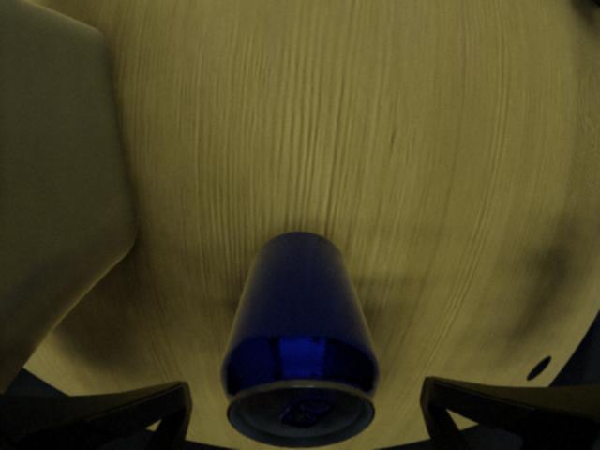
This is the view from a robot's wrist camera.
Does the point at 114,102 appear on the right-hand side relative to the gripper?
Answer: Nope
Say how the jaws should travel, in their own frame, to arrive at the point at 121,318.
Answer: Move 17.7 centimeters to the left, 1.8 centimeters down and 11.7 centimeters forward.
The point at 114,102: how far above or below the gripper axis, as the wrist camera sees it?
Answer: That's 15.5 centimeters up, gripper frame.
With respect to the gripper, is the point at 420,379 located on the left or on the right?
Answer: Easy: right.
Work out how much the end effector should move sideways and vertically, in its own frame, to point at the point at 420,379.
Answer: The alignment correction needed for the point at 420,379 in the gripper's frame is 13.1 centimeters to the right and 9.9 centimeters down.
